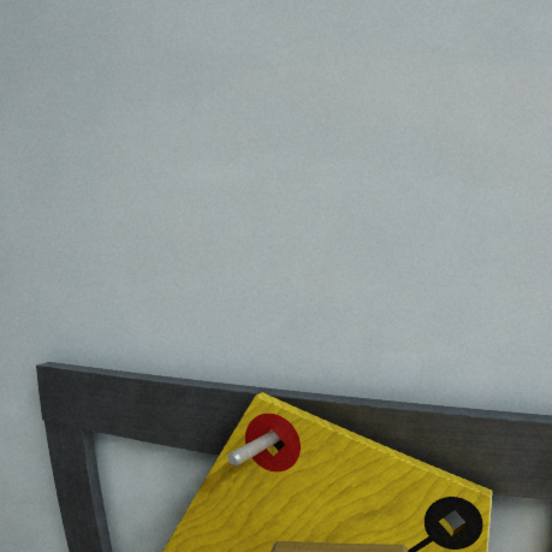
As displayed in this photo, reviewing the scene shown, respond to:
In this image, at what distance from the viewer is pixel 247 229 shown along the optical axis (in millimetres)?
238

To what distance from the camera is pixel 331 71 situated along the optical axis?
0.713 ft

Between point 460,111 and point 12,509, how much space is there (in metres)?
0.349

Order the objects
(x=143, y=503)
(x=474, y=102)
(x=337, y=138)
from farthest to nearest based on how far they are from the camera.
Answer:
(x=143, y=503)
(x=337, y=138)
(x=474, y=102)

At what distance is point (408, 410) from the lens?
20.0cm

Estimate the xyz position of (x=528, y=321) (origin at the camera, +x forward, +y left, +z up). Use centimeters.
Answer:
(19.1, -9.0, -1.5)

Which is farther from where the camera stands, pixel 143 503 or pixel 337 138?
pixel 143 503

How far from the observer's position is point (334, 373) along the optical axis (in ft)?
0.739

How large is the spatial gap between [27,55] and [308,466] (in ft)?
0.873

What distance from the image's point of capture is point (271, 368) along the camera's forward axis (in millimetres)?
238

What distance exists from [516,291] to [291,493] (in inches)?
4.55

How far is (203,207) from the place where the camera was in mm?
246

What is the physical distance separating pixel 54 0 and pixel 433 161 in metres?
0.229

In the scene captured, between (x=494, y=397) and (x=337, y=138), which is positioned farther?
(x=337, y=138)

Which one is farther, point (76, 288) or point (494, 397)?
point (76, 288)

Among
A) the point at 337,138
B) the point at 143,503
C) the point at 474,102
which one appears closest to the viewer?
the point at 474,102

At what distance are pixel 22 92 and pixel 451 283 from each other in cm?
25.3

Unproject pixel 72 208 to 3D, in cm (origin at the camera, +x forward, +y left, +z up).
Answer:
(28.1, 10.4, 3.6)

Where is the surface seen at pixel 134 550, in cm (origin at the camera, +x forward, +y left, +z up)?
(28.5, 8.3, -14.7)

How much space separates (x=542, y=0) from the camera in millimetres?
180

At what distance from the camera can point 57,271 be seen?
28.9cm

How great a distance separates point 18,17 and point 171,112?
0.464 feet

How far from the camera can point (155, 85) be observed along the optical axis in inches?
10.01
